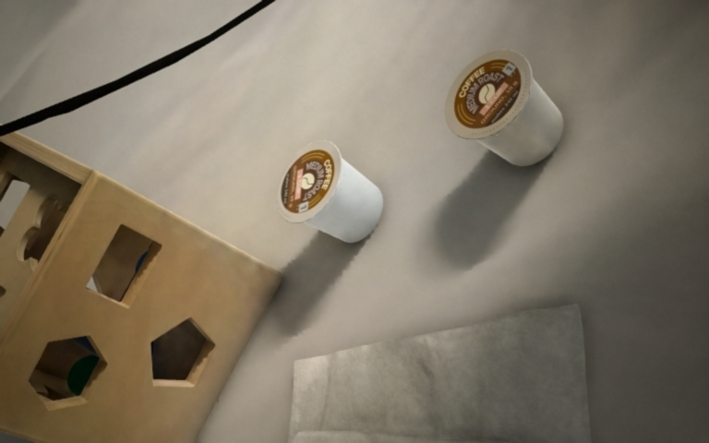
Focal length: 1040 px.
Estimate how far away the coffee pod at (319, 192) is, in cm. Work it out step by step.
Real size ≈ 6.0 cm
Edges: (288, 161), (364, 237)
Size in pixels = √((364 - 288)² + (237 - 161)²) = 107 px
Depth = focal length × real size / size in pixels = 1040 × 6.0 / 107 = 58.3 cm
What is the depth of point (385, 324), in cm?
55.6
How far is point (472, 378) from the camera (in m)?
0.501
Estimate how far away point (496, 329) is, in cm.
50.2
